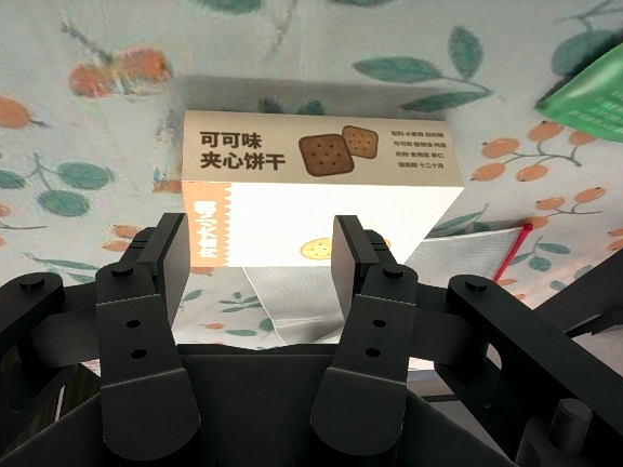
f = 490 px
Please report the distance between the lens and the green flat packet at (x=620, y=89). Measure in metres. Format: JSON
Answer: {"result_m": 0.259}
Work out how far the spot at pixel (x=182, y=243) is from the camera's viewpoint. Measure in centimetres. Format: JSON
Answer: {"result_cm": 14.6}
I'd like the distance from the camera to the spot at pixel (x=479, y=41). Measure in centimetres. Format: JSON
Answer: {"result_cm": 23.3}
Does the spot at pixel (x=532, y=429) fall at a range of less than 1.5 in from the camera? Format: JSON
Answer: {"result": false}
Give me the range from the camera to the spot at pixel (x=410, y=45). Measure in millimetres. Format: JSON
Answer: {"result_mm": 231}
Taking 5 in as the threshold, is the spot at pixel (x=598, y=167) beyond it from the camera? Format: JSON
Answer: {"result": true}
